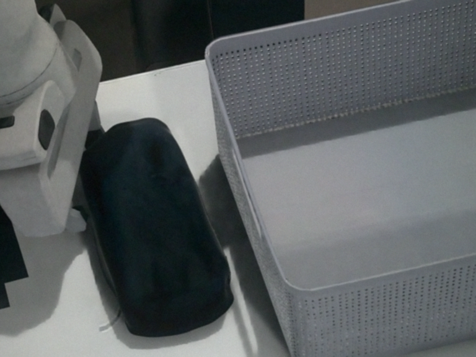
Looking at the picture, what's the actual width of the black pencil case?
roughly 0.10 m

